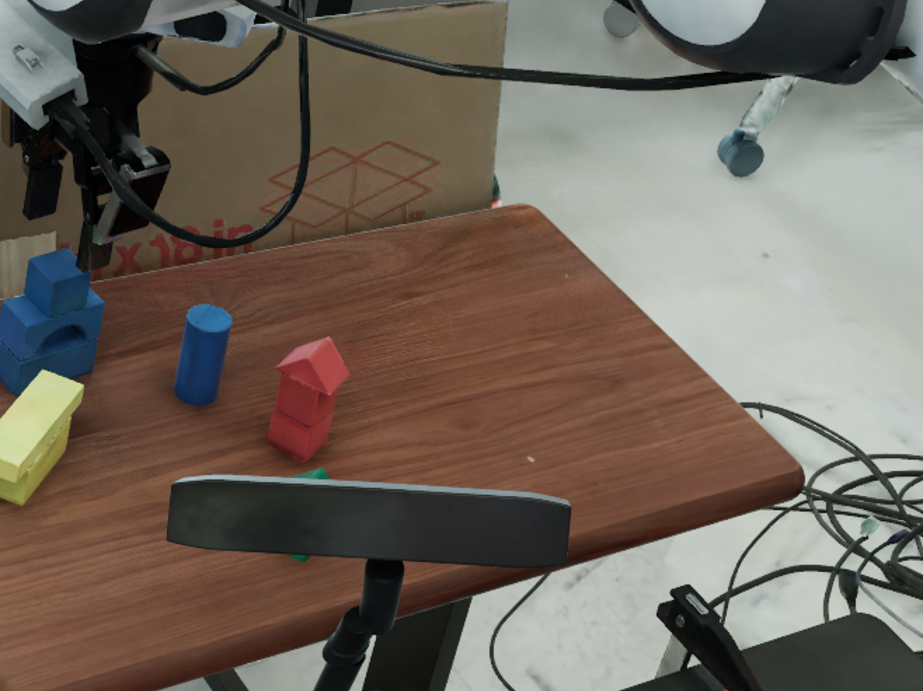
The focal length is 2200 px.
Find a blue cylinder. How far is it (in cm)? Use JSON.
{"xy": [199, 380], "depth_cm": 142.7}
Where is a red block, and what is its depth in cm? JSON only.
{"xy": [310, 369], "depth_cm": 137.4}
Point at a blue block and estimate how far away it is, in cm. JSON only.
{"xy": [24, 332], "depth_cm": 138.3}
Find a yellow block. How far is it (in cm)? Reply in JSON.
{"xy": [11, 432], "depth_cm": 131.3}
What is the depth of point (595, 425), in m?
1.507
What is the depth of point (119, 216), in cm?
130.9
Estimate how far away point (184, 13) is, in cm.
114.7
